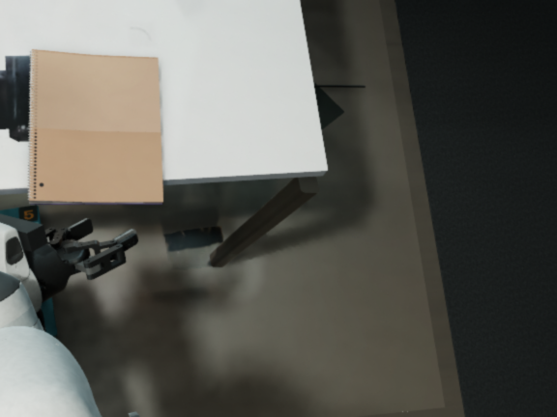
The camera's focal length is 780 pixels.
Which object has the greater depth, the spot at x=400, y=227 or the spiral notebook at x=89, y=140?
Answer: The spot at x=400, y=227
How far from the camera would you say the spot at x=156, y=375 is?
Answer: About 6.1 ft
Does the spot at x=398, y=64 or the spot at x=99, y=211 sit farther from the camera?
Answer: The spot at x=398, y=64
Farther one, the spot at x=83, y=41 or the spot at x=186, y=213?
Answer: The spot at x=186, y=213
What depth does the camera see the spot at x=140, y=232 at?
Answer: About 6.5 ft
